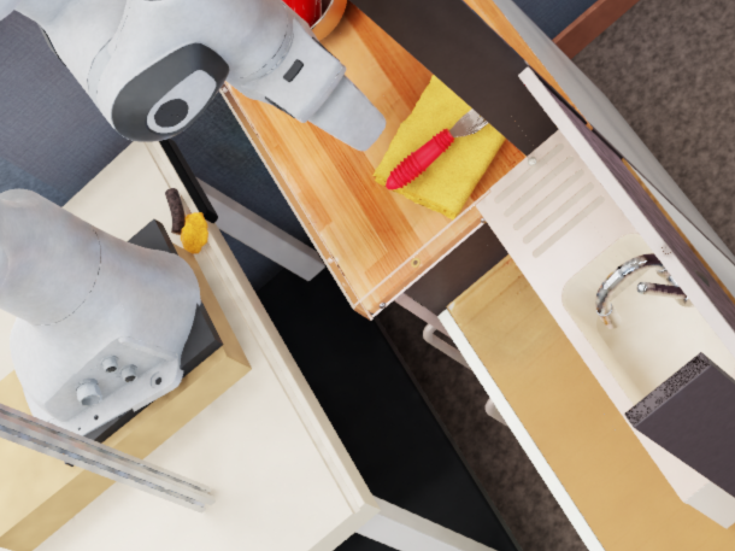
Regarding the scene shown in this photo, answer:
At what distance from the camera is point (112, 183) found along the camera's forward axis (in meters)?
2.051

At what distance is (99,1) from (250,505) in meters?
0.509

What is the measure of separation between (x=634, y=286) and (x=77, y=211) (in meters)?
0.674

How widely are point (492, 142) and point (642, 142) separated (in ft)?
1.750

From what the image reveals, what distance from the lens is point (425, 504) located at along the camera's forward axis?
2128mm

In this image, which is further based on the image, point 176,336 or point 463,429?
point 463,429

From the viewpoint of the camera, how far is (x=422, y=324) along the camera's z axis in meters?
2.330

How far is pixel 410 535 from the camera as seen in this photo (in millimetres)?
1870

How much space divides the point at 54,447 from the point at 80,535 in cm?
27.6

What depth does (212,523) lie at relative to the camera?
1.832m

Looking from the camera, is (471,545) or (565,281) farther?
(471,545)

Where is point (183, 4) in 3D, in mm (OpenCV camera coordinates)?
(-153, -226, 1559)

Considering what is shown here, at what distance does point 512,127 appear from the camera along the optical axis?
1.676 metres

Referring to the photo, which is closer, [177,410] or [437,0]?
[437,0]

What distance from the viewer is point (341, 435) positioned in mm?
2217

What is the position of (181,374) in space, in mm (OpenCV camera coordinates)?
(-182, 97, 1838)

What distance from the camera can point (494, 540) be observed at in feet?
6.784
